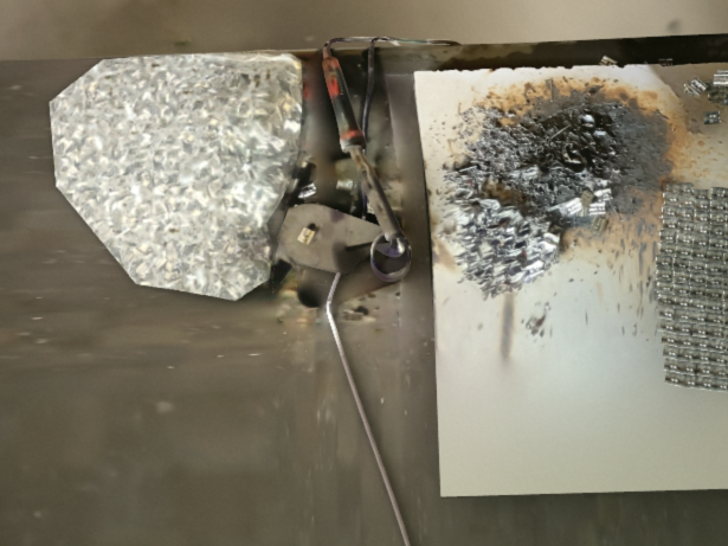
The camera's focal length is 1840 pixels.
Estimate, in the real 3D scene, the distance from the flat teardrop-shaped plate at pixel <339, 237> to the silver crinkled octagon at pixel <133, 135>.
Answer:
0.27 metres
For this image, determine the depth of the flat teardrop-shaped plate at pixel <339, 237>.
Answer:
2.08 metres
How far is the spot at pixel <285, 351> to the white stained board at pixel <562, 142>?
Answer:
0.39 metres
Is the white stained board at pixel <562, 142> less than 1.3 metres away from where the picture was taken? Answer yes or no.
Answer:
no
